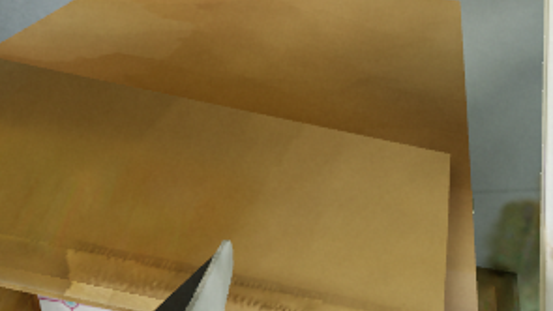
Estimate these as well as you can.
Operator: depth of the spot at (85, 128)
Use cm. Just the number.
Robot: 25.8
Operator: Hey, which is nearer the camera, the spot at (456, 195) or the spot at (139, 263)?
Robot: spot at (139, 263)
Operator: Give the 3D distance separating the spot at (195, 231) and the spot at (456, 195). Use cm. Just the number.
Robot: 11.0
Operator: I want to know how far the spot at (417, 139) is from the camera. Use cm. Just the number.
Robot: 30.1
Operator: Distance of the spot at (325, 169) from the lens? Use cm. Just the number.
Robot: 24.9
